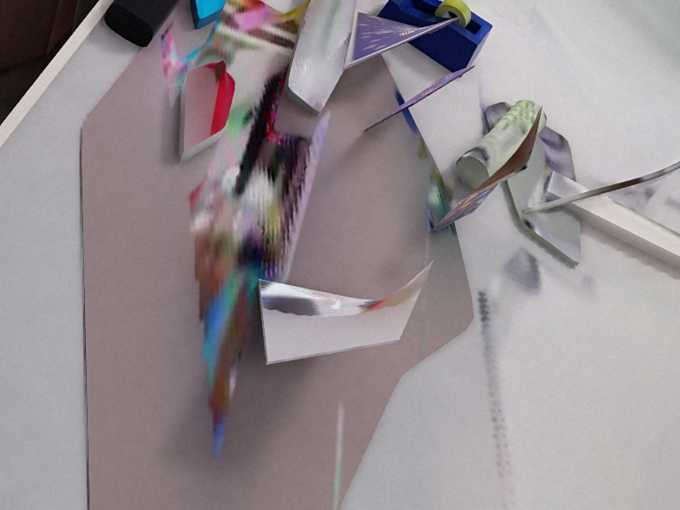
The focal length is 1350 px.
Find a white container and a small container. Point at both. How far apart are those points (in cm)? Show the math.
White container: at (309, 327), depth ≈ 149.0 cm
Small container: at (199, 125), depth ≈ 168.0 cm
Offset across the image ≈ 27.9 cm
Depth offset = 168.0 - 149.0 = 19.0 cm
Distance = √(offset across the image² + depth offset²) = √(27.9² + 19.0²) = 33.8 cm
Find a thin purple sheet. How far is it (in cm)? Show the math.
Location: (429, 90)
Edges: (363, 131), (466, 67)
Size in the image = √((466 - 363)² + (131 - 67)²) = 121 px
True size ≈ 16.2 cm
Depth = focal length × true size / size in the image = 1350 × 16.2 / 121 = 180.7 cm
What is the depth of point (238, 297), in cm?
159.2
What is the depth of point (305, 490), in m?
1.495
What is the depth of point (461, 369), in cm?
166.2
